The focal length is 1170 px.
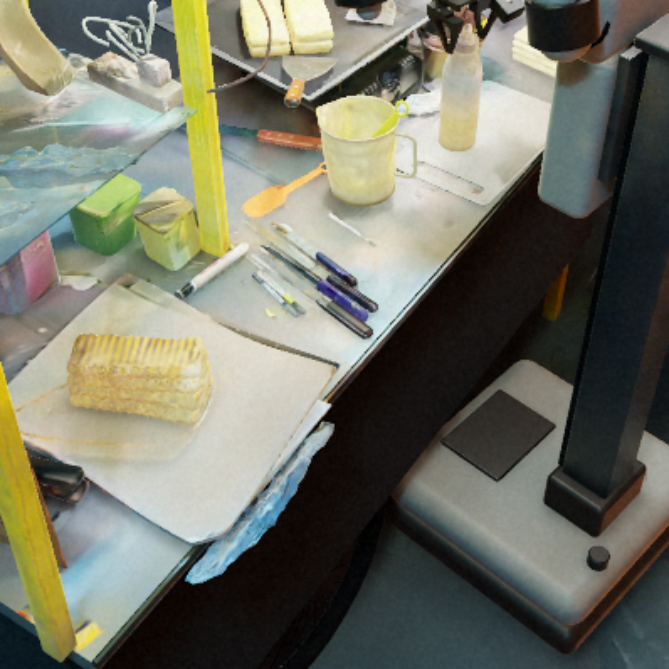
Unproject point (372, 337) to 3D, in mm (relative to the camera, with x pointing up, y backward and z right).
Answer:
(-3, -1750, 56)

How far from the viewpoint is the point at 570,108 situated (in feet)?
5.596

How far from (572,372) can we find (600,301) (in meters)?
0.913

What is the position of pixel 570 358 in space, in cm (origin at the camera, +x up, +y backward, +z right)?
(-5.8, -285.2, 57.3)

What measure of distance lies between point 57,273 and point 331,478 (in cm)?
55.0

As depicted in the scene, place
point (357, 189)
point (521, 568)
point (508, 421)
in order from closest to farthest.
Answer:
point (357, 189)
point (521, 568)
point (508, 421)

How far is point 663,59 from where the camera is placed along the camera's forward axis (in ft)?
5.211

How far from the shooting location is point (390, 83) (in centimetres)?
209.0

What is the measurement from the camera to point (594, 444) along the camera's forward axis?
2.144 m

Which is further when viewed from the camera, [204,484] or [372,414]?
[372,414]

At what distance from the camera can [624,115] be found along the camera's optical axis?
1691 millimetres

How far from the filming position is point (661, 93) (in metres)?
1.620

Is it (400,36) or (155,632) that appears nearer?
(155,632)

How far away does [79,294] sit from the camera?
5.959 feet

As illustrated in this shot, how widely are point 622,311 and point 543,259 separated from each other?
60.6 centimetres

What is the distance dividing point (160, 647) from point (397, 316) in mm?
588

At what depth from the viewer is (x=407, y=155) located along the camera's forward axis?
6.727 ft
